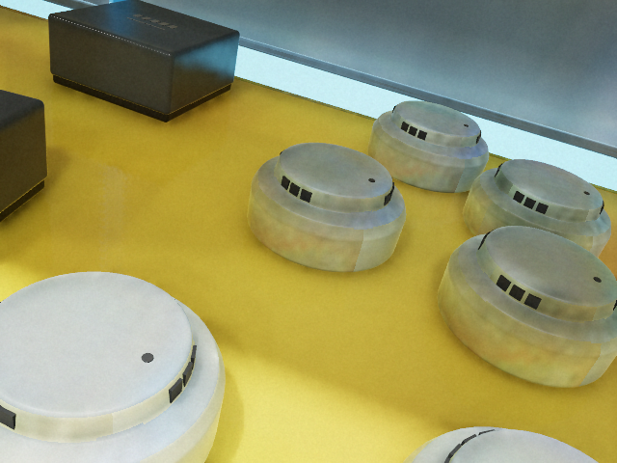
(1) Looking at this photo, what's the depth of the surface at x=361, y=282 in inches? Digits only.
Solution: 12.9
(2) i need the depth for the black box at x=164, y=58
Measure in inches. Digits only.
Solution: 16.7
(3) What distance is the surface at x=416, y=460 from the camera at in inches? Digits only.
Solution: 7.6
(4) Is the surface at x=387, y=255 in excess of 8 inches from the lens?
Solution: Yes
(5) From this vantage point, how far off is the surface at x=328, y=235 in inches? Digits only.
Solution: 12.3
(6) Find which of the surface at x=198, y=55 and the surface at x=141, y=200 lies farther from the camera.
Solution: surface at x=198, y=55
